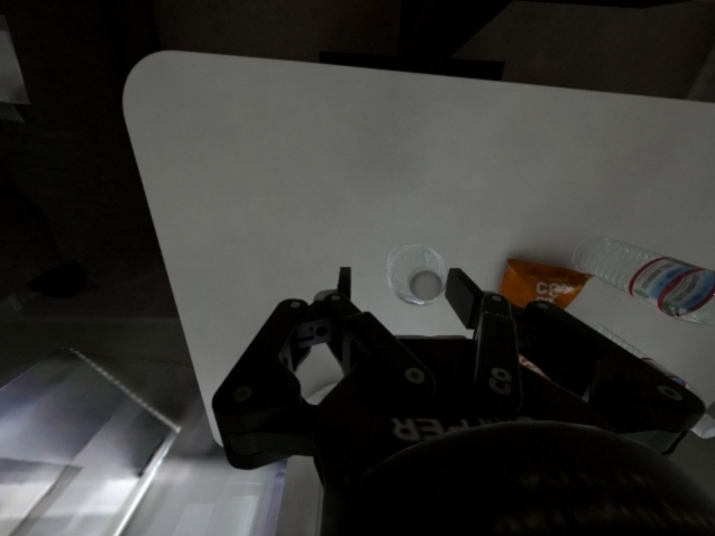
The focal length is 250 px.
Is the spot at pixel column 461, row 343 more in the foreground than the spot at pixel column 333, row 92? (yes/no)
Yes.
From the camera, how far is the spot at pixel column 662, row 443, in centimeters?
That's 7.5 cm.
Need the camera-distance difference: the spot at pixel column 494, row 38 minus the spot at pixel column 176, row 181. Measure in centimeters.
Depth difference is 53.8 cm.
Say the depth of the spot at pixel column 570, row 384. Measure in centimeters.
Depth: 10.2 cm.
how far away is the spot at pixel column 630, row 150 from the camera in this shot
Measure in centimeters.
I'd estimate 36.4 cm.
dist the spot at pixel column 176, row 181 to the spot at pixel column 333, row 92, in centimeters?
It's about 24.8 cm.
